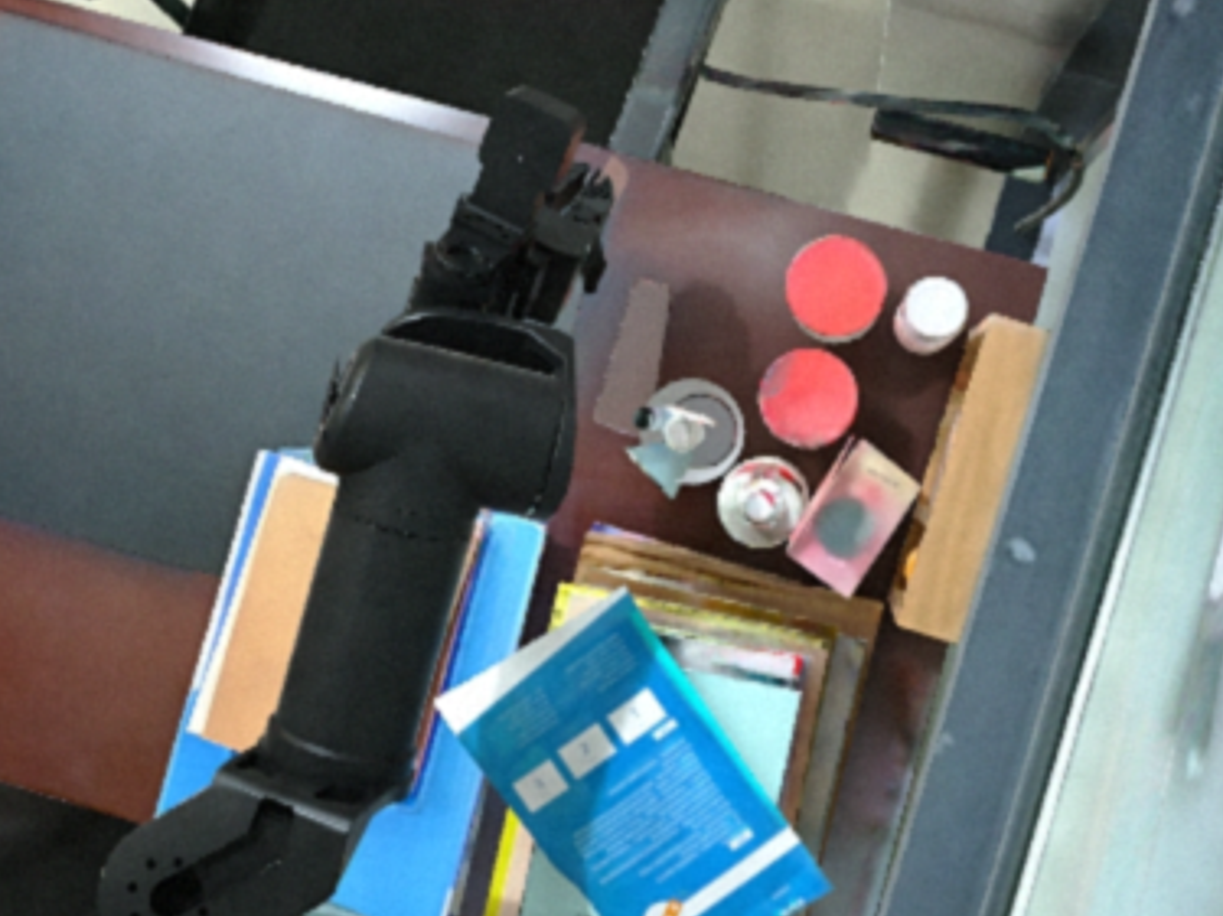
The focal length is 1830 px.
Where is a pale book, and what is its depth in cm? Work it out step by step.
Location: (774, 669)
Edge pixels: (665, 648), (792, 673)
Size in the image = sqrt((792 - 665)^2 + (673 - 648)^2) = 129 px
Real size: about 8.1 cm
Depth = focal length * real size / size in the image = 1830 * 8.1 / 129 = 114.9 cm
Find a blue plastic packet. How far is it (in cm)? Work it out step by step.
Location: (644, 816)
Edge pixels: (545, 856), (723, 733)
Size in the image = sqrt((723 - 545)^2 + (856 - 733)^2) = 216 px
Real size: about 13.5 cm
Depth = focal length * real size / size in the image = 1830 * 13.5 / 216 = 114.4 cm
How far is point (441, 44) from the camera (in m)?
1.780
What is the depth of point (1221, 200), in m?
1.003
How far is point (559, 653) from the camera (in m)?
1.135
